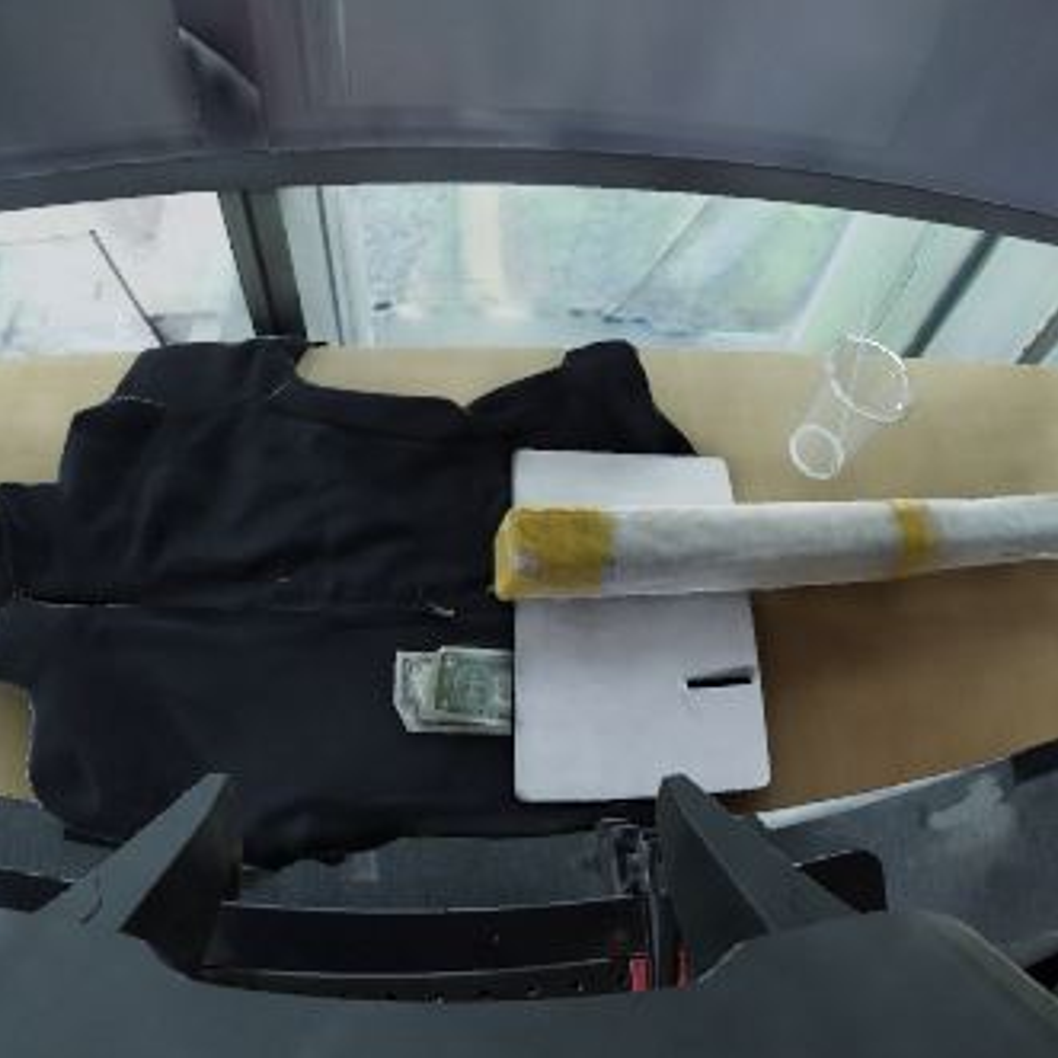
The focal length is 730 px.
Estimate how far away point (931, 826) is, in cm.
103.3
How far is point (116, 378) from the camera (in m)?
0.711
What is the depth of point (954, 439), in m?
0.683
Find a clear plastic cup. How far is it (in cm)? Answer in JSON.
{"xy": [810, 442], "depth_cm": 62.8}
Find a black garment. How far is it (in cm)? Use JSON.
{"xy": [241, 612], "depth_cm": 55.6}
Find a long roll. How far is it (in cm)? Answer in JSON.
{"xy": [752, 551], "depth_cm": 52.7}
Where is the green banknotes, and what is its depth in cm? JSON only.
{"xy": [461, 704], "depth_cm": 50.9}
